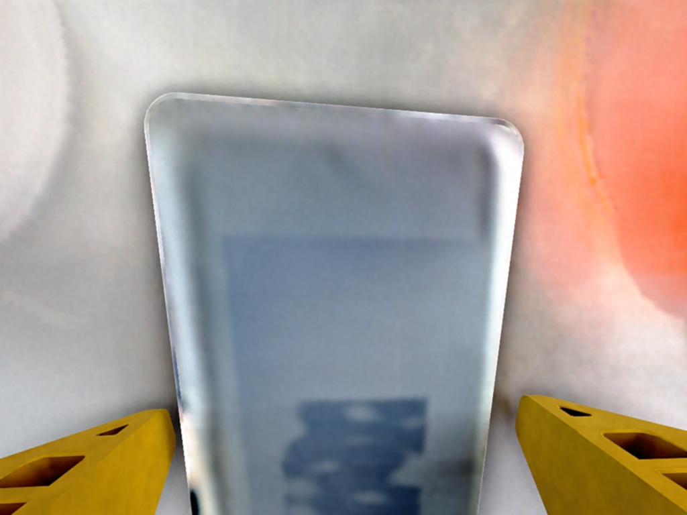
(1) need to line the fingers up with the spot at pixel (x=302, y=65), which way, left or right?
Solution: Left
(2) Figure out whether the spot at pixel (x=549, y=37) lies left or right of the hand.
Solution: Right
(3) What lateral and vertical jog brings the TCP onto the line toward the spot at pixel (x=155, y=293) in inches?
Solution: 2.0in left, then 1.3in up
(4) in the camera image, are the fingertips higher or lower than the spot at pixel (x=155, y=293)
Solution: Lower
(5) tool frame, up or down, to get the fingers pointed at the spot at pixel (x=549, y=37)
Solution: Up
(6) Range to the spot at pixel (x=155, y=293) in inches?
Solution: Approx. 3.3in
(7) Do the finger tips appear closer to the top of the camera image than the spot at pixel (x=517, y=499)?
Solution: Yes
